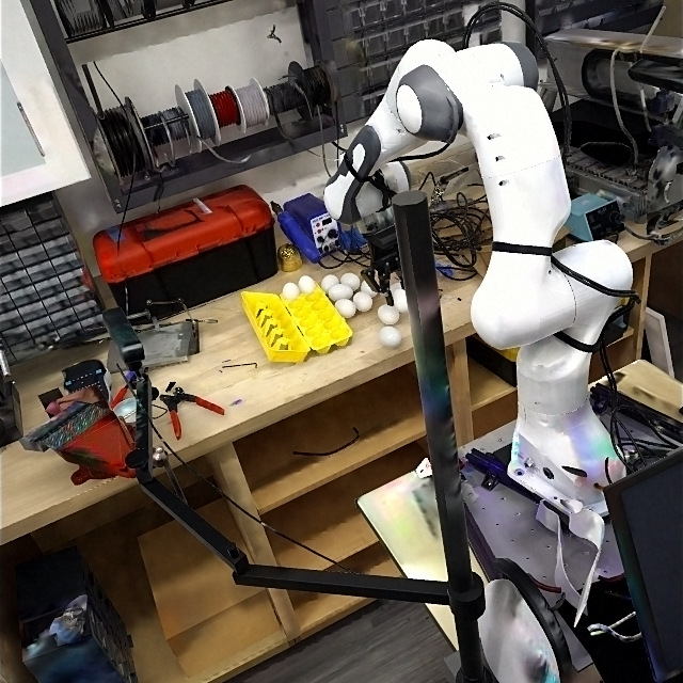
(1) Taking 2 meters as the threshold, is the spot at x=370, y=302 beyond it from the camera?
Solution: No
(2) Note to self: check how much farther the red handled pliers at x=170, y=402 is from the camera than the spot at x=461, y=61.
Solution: Approximately 0.57 meters
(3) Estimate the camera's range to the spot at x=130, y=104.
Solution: Approximately 1.67 meters
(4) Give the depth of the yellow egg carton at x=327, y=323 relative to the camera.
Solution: Approximately 1.64 meters
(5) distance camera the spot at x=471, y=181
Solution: Approximately 2.18 meters
